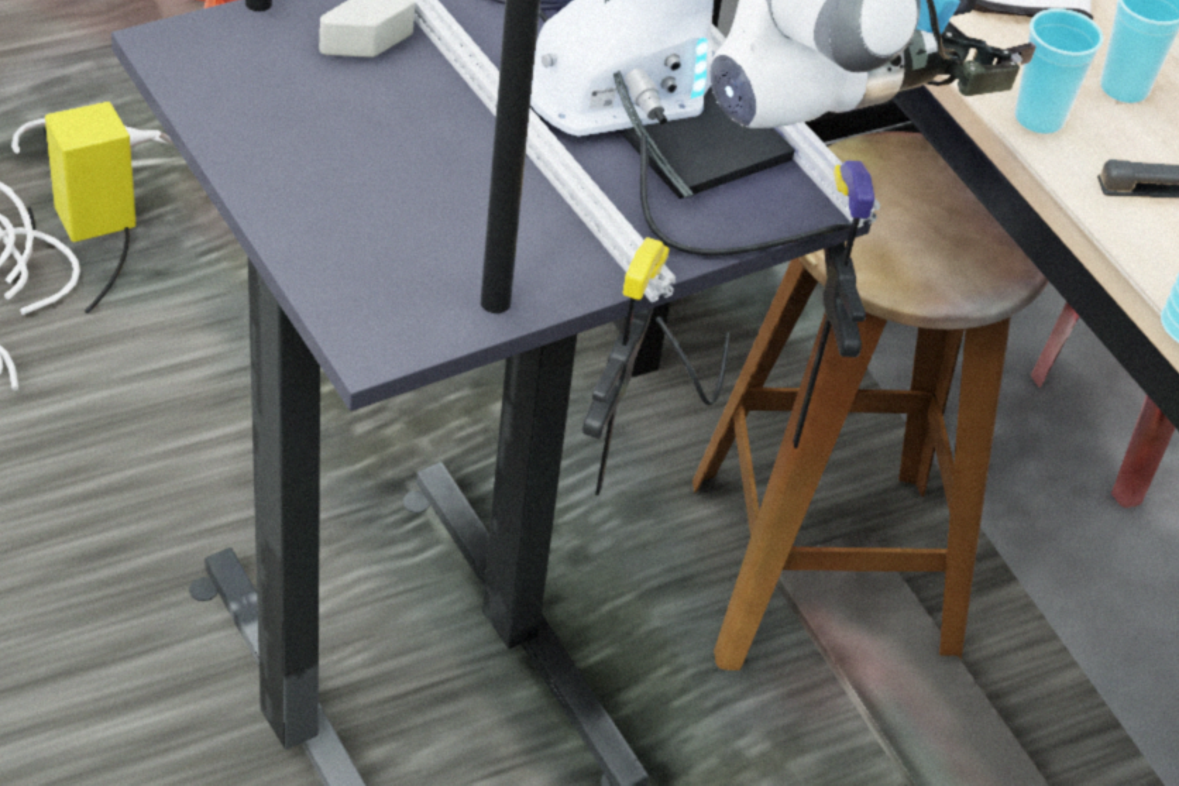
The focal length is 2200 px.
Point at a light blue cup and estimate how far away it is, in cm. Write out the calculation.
Location: (1075, 41)
Endpoints: (1022, 126), (1076, 11)
Span in pixels = sqrt((1076 - 1022)**2 + (126 - 11)**2) = 127 px
Actual span ~ 12.9 cm
Distance = focal length * actual span / span in pixels = 2200 * 12.9 / 127 = 223.5 cm
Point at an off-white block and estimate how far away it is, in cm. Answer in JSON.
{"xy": [387, 7], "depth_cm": 236.9}
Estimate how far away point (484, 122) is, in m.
2.33
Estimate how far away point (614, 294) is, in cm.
216.6
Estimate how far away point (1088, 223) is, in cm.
222.1
